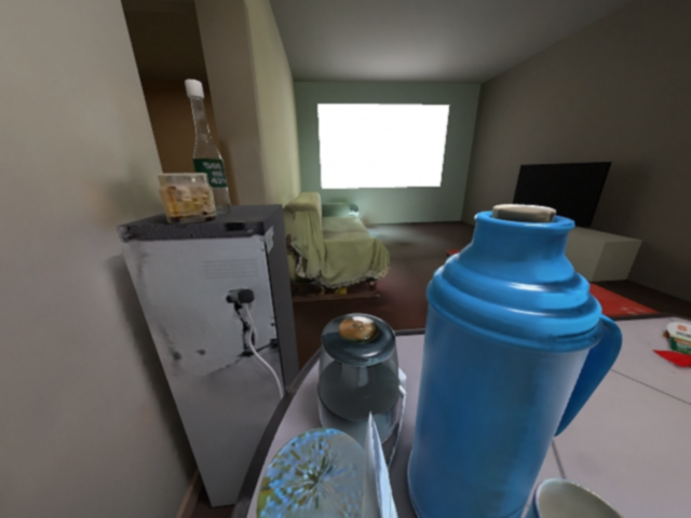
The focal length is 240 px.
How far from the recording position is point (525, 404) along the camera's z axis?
0.582 ft

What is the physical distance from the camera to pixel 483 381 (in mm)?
184

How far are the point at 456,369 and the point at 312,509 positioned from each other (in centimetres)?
13.9

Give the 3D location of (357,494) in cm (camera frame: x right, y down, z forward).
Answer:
(0.8, 15.9, 16.3)

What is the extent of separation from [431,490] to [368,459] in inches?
9.21

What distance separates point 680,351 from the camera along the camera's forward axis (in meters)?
0.535

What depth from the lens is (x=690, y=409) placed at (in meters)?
0.410

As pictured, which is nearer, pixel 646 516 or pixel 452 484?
pixel 452 484

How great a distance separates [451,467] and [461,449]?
31mm

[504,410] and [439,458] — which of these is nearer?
[504,410]

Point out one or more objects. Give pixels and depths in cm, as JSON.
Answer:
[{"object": "blue thermos", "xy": [520, 367], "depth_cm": 16.8}, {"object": "thin package", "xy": [375, 496], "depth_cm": 9.2}, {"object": "red candy wrapper", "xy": [681, 359], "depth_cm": 50.5}]

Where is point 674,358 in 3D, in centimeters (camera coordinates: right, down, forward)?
(69.2, 21.0, 51.1)

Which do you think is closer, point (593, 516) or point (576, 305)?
point (576, 305)

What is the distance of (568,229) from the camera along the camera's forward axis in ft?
0.538

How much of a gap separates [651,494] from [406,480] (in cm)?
30.4

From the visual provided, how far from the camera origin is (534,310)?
6.38 inches

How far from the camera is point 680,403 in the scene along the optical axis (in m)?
0.422

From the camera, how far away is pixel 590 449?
0.354 meters
